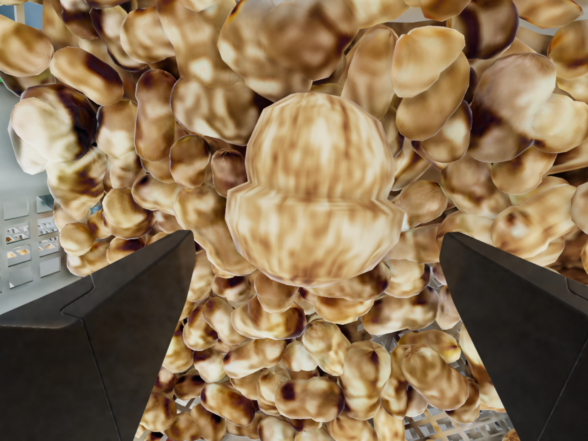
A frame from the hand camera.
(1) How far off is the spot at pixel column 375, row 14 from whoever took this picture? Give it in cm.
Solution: 12.5 cm
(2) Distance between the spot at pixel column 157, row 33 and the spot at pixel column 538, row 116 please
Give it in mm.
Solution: 157 mm
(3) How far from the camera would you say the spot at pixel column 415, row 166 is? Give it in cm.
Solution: 19.1 cm
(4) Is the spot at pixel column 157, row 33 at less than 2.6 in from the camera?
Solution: No
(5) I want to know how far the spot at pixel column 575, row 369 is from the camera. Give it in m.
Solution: 0.065 m
